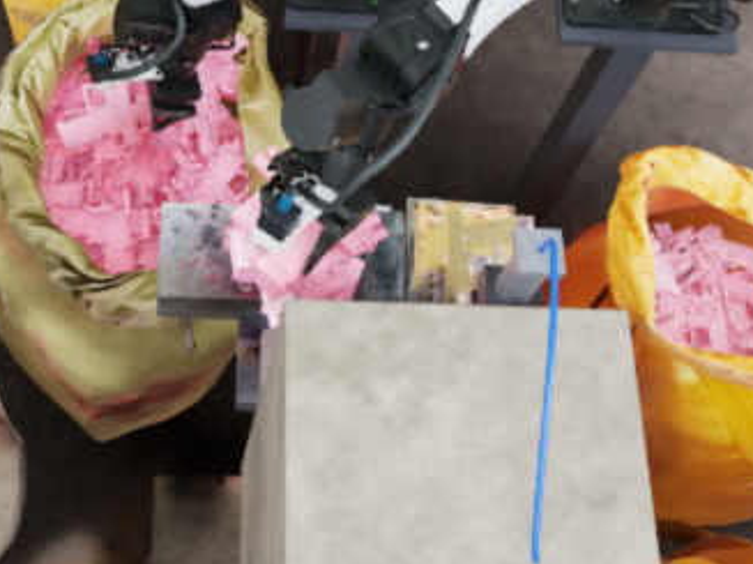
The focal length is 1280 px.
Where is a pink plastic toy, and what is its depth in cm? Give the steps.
Position in the image: (712, 321)
Edge pixels: (656, 308), (748, 321)
Apparent size = sqrt((748 - 656)**2 + (321 - 308)**2) = 93 px
Actual size ~ 13.7 cm
Distance from the camera = focal length * actual size / apparent size = 1280 * 13.7 / 93 = 188.6 cm
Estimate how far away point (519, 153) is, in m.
2.48
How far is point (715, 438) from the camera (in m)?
1.76
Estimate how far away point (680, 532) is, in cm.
203.2
